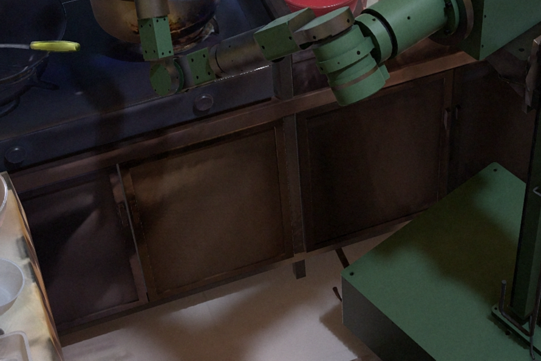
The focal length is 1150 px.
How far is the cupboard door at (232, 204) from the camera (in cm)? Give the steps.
True size ≈ 36.5 cm
Endpoints: (133, 233), (288, 188)
Size in pixels = √((288 - 133)² + (233 - 188)²) = 161 px
Distance from the camera = focal length · true size / size in pixels = 1150 · 36.5 / 161 = 260.7 cm
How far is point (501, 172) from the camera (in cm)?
279.6
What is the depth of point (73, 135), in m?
2.316
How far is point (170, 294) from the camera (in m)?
2.746
